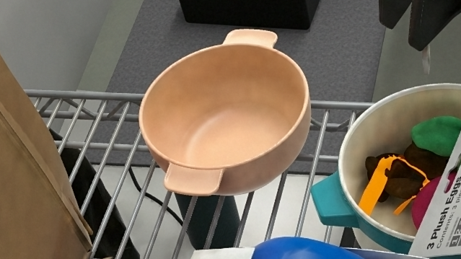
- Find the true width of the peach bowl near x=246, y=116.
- About 121 millimetres, judging by the image.
